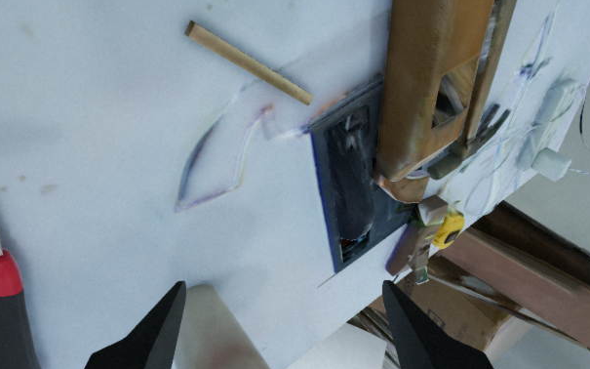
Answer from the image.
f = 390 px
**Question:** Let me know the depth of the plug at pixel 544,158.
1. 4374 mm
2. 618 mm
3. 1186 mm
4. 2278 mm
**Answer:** 2.

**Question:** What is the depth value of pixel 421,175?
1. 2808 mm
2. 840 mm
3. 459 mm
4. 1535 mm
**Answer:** 3.

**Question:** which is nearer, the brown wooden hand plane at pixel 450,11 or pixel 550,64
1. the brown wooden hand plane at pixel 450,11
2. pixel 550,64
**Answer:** 1.

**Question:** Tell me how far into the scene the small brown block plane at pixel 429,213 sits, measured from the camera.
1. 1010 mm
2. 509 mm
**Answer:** 2.

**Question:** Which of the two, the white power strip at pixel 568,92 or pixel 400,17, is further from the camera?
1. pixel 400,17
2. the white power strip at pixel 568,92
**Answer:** 2.

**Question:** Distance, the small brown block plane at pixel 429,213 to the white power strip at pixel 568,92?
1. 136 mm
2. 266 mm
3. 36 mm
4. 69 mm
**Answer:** 2.

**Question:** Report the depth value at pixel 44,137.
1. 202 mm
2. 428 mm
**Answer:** 1.

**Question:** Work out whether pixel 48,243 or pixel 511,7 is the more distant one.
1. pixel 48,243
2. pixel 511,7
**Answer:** 2.

